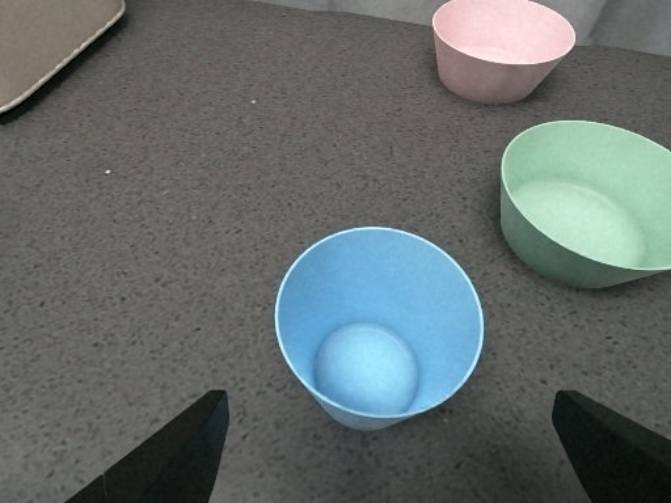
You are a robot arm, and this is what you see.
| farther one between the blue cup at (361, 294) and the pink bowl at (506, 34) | pink bowl |
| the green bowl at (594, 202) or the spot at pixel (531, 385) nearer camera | spot at pixel (531, 385) |
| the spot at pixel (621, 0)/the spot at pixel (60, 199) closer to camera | spot at pixel (60, 199) |
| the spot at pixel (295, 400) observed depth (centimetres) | 19.9 |
